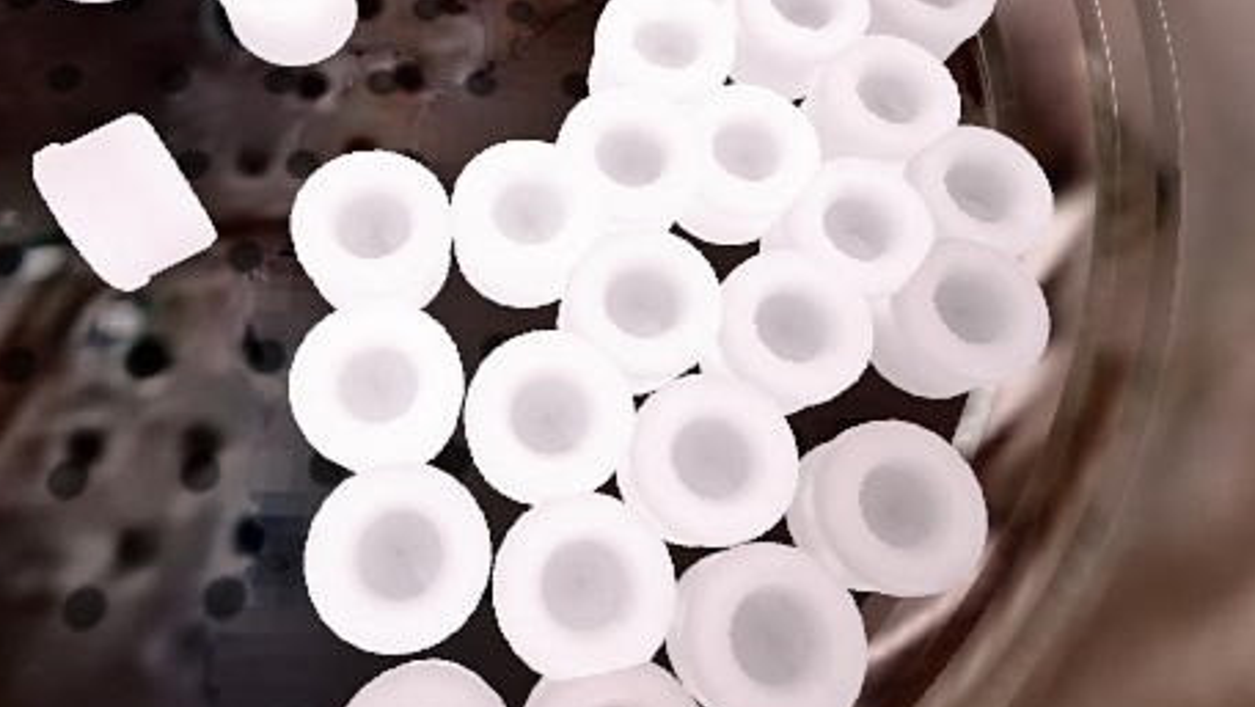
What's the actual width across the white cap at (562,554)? About 24 mm.
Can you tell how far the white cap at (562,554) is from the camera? 104 mm.
